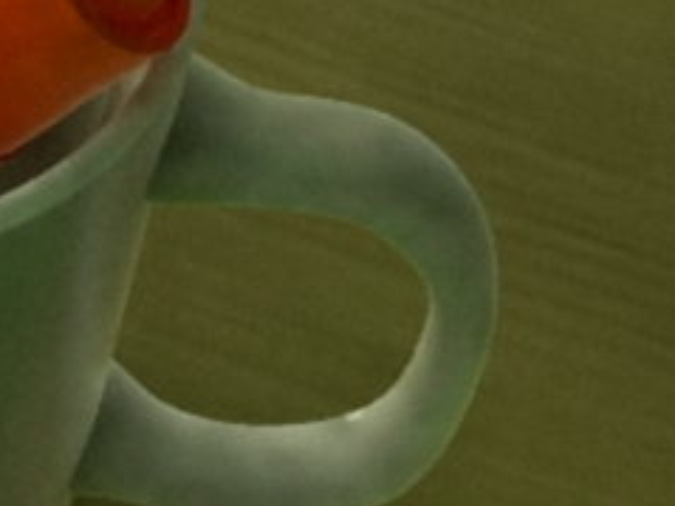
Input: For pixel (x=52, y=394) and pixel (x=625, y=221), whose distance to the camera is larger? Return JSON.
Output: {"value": "pixel (x=625, y=221)"}
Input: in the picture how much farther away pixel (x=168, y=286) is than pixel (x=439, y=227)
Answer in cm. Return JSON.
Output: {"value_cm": 11.2}
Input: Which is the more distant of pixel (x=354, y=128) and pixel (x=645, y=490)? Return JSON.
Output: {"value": "pixel (x=645, y=490)"}
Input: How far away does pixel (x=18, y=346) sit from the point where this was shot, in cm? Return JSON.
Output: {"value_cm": 21.5}
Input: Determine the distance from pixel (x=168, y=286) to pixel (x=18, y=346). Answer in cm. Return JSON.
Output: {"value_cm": 12.5}
